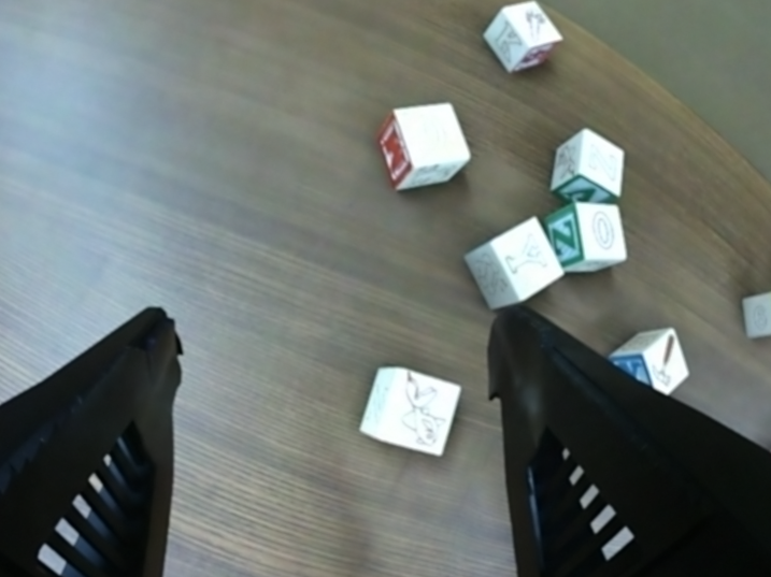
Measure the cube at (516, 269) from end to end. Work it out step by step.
Actual size ≈ 3.0 cm
Opposite edges: (499, 236), (530, 295)
Size in pixels = √((530 - 499)² + (295 - 236)²) = 67 px
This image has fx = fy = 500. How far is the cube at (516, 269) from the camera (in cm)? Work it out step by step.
Depth = focal length × actual size / size in pixels = 500 × 3.0 / 67 = 22.4 cm
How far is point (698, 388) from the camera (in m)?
0.25
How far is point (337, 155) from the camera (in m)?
0.24
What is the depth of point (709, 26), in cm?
23.9
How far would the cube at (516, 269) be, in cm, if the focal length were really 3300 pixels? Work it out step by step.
Depth = focal length × actual size / size in pixels = 3300 × 3.0 / 67 = 147.8 cm
